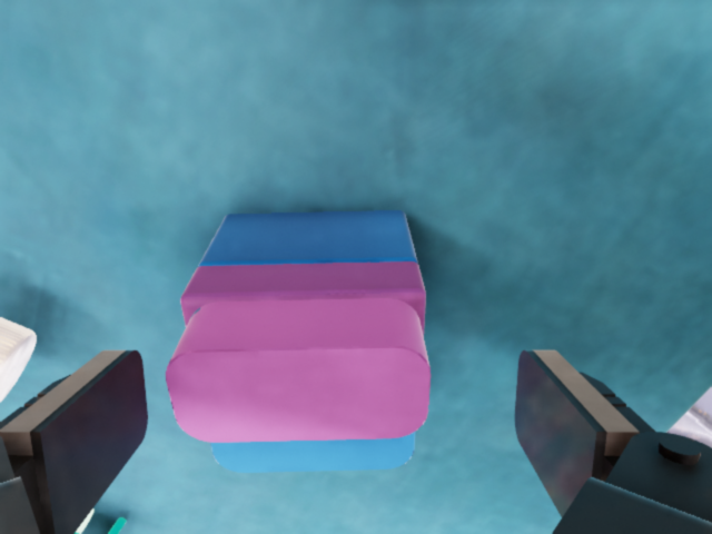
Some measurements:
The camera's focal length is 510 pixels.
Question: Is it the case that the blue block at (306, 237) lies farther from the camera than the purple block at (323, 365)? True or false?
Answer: true

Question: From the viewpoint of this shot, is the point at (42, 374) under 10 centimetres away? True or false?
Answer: false

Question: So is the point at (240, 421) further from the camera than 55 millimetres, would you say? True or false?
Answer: true

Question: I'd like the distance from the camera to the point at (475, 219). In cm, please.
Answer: I'd estimate 18.6 centimetres.

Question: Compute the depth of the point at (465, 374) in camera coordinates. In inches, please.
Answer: 8.7 inches.

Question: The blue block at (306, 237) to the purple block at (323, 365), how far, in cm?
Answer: Approximately 5.7 centimetres.

